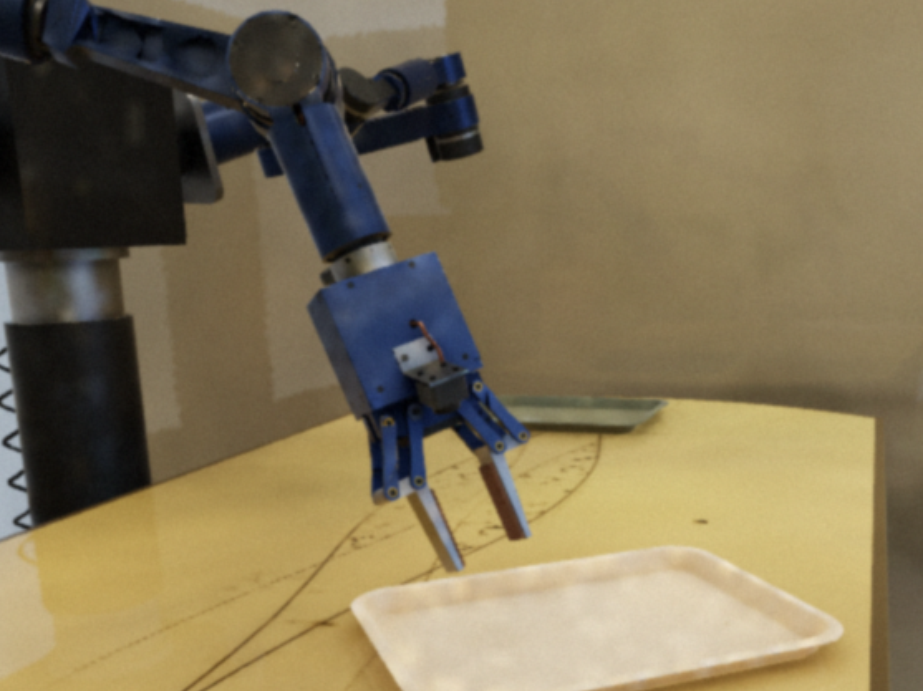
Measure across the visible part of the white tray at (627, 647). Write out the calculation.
Real size ≈ 30.4 cm
Opposite edges: (384, 662), (801, 599)
Size in pixels = √((801 − 384)² + (662 − 599)²) = 422 px
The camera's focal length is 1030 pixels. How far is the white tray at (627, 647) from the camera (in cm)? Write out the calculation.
Distance from the camera = focal length × real size ÷ size in pixels = 1030 × 30.4 ÷ 422 = 74.2 cm
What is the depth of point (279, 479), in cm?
125.4
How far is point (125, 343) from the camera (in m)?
1.35
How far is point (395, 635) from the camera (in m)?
0.75
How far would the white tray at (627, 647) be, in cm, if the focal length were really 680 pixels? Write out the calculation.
Distance from the camera = focal length × real size ÷ size in pixels = 680 × 30.4 ÷ 422 = 49.0 cm
